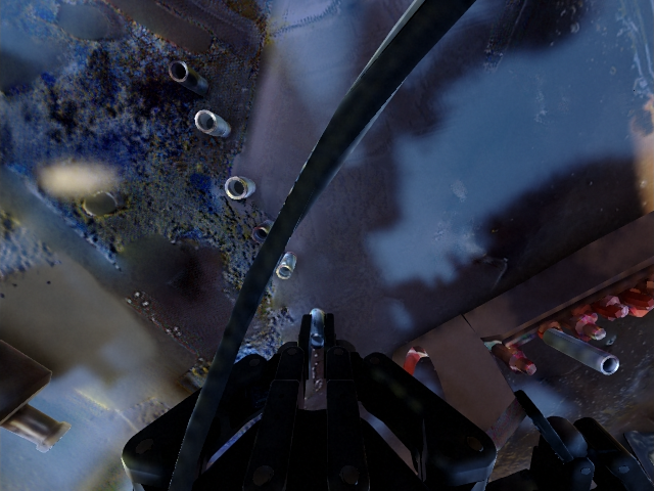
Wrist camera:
Question: Between the spot at (330, 364) and the silver socket @ (563, 342), which is further from where the shot was taken?
Answer: The silver socket @ (563, 342).

Question: Could you estimate how far the spot at (451, 425) is from the camera, in inches? Roughly is fine. Write numbers in words.
Answer: Four inches.

Question: What distance separates the spot at (264, 447) from the camera, in inches? Roughly is fine. Write numbers in words.
Answer: Three inches.

Question: The spot at (538, 486) vs the spot at (421, 397): is the first one farther from the camera?
Answer: Yes.

Question: How far is the spot at (20, 387) from me, looking through this camera, in inches? Roughly is fine. Write numbers in words.
Answer: Nine inches.

